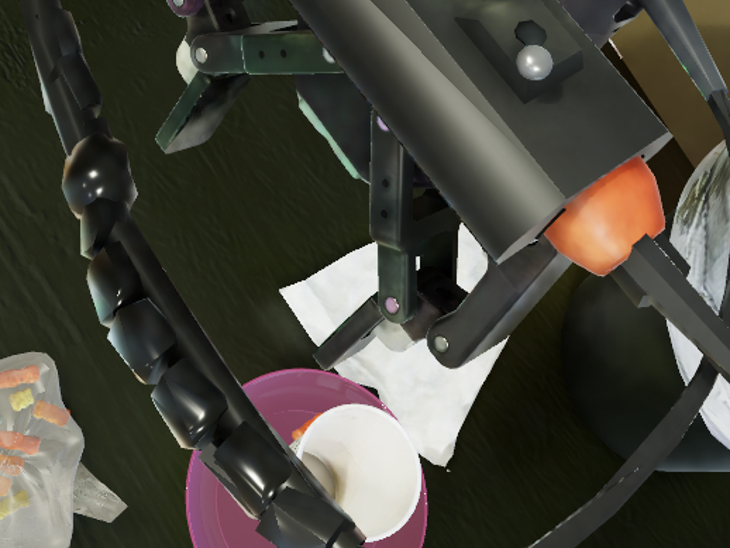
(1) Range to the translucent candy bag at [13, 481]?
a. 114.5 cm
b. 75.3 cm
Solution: b.
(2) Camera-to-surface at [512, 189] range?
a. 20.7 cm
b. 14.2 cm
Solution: a.
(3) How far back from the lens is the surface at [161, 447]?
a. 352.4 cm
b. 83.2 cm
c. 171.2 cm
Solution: b.
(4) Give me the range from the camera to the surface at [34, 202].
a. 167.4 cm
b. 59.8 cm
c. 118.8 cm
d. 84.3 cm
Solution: d.
